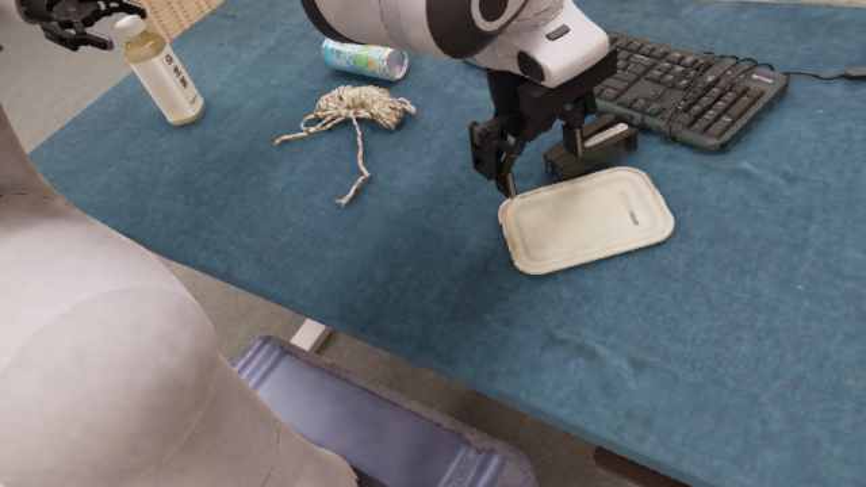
Of the rope at (383,115) and the white plastic tray, the one with the larger depth is the rope.
The range from the camera to the black stapler is 728 millimetres.
Taking its longest dimension, the white plastic tray measures about 178 millimetres.
In reality, the bottle at (176,91) is 69 millimetres wide.
